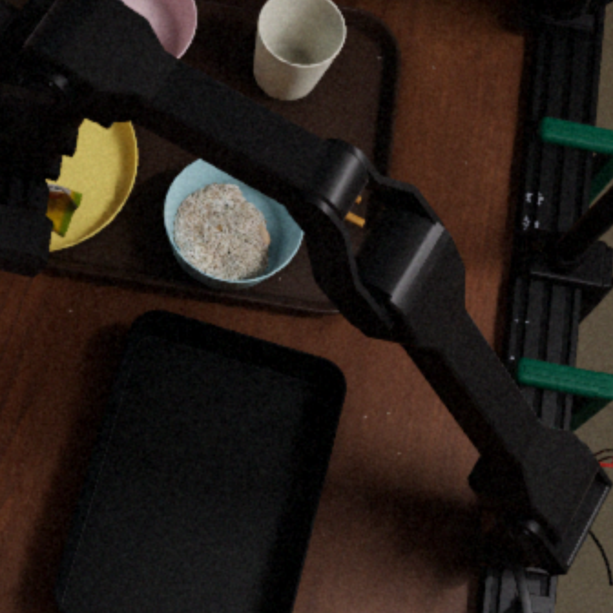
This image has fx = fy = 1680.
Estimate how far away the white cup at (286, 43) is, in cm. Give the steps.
Physical span: about 7.6 cm
Opposite edges: (255, 40), (340, 49)
Span in pixels = sqrt((340 - 255)^2 + (49 - 40)^2) = 85 px
Depth = focal length * physical span / span in pixels = 1680 * 7.6 / 85 = 150.2 cm
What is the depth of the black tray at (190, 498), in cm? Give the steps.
Physical span: about 18.6 cm
Opposite edges: (91, 457), (313, 523)
Span in pixels = sqrt((313 - 91)^2 + (523 - 457)^2) = 232 px
Depth = focal length * physical span / span in pixels = 1680 * 18.6 / 232 = 134.7 cm
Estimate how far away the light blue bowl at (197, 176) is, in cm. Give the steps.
Physical span: about 11.4 cm
Opposite edges: (165, 200), (282, 266)
Span in pixels = sqrt((282 - 165)^2 + (266 - 200)^2) = 134 px
Depth = focal length * physical span / span in pixels = 1680 * 11.4 / 134 = 142.9 cm
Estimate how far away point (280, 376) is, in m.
1.417
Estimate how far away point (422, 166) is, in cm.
149.7
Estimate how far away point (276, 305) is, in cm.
142.0
